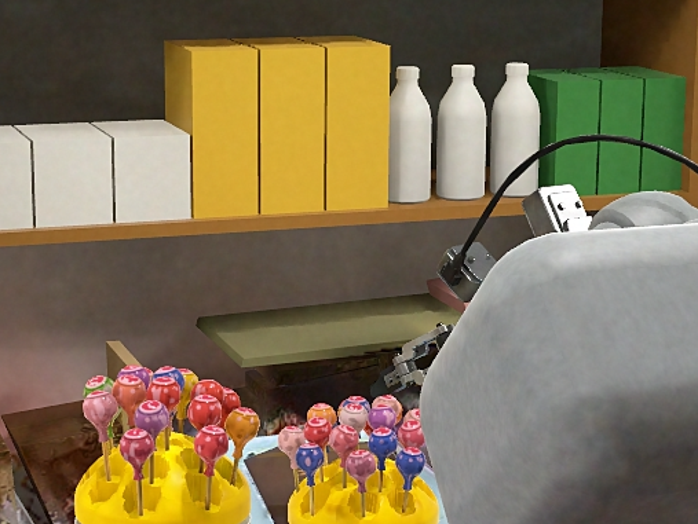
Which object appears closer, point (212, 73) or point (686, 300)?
point (686, 300)

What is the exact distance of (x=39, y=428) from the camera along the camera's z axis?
8.457 ft

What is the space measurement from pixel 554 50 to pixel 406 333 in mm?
584

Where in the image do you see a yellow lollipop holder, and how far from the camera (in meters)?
(324, 505), 1.671 meters

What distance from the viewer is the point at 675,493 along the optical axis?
2.426ft

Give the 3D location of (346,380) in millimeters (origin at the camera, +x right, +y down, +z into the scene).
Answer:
(-4, 174, 2739)

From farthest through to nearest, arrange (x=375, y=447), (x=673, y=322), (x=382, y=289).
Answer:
(x=382, y=289) > (x=375, y=447) > (x=673, y=322)

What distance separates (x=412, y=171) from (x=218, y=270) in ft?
1.128

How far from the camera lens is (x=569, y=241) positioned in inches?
29.76

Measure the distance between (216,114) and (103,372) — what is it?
1.521 ft

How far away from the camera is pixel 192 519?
54.28 inches

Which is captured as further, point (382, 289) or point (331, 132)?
point (382, 289)

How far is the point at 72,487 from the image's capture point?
2550 mm

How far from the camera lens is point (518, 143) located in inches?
104.58

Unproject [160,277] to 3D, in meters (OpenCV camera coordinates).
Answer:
(-0.276, 0.022, 2.721)

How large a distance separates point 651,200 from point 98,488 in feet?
1.534

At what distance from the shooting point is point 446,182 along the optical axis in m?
2.646

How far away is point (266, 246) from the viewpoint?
276.6 cm
